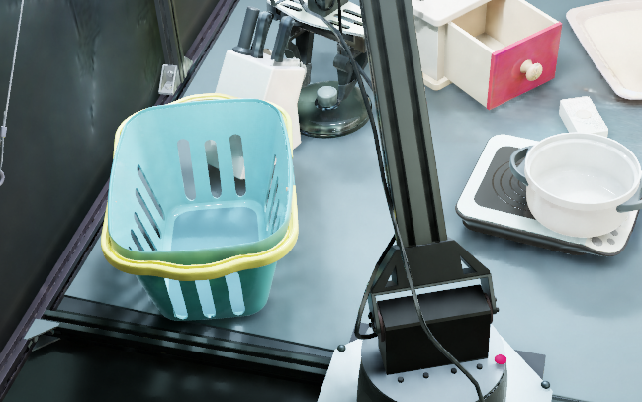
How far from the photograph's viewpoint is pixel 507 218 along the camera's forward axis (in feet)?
3.819

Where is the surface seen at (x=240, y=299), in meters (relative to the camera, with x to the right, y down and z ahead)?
(-0.085, 0.105, 1.138)

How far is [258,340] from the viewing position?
1099mm

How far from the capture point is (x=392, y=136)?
886 millimetres

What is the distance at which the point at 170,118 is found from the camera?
119.6 cm

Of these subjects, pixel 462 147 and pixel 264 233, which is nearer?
pixel 264 233

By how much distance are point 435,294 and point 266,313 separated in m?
0.271

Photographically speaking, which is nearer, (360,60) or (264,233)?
(264,233)

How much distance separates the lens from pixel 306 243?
1.201 m

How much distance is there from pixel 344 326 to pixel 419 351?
209 millimetres

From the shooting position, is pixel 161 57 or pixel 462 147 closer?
pixel 462 147

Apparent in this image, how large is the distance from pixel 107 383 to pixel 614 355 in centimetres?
49.9

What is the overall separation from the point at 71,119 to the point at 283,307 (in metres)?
0.315

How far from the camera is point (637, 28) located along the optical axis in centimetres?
148.1

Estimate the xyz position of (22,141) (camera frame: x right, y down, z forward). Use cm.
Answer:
(-30.4, -6.1, 107.3)

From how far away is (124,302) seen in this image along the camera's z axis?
1.145 metres

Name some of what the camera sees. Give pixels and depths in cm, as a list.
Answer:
- white pot (558, 176): 120.1 cm
- dark utensil handle (277, 60): 122.6 cm

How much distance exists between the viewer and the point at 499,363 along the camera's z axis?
0.915 metres
